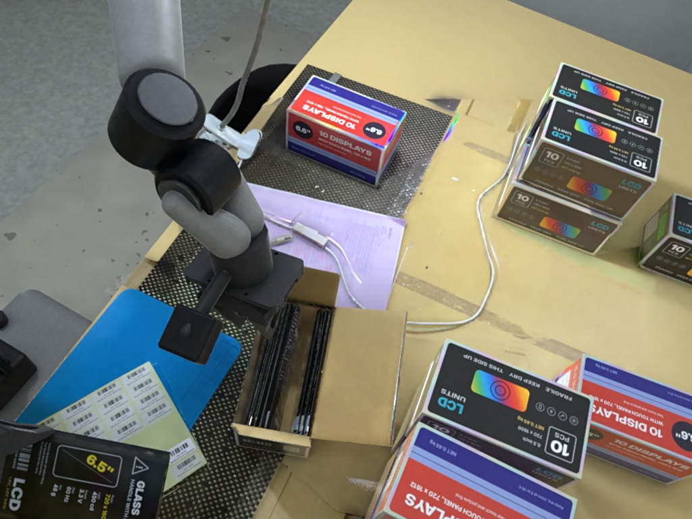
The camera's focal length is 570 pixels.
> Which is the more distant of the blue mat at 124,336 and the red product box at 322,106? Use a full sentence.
When the blue mat at 124,336 and the red product box at 322,106 are compared by camera distance, the farther is the red product box.
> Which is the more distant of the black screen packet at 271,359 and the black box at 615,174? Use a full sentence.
When the black screen packet at 271,359 and the black box at 615,174 are compared by camera distance, the farther is the black box.
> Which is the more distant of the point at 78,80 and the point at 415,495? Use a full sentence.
When the point at 78,80 and the point at 415,495 are compared by camera distance, the farther is the point at 78,80.
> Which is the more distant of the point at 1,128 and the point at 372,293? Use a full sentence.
When the point at 1,128 and the point at 372,293 are compared by camera distance, the farther is the point at 1,128.
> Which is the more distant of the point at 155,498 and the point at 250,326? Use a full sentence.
When the point at 155,498 and the point at 250,326 are compared by camera distance, the farther is the point at 250,326.
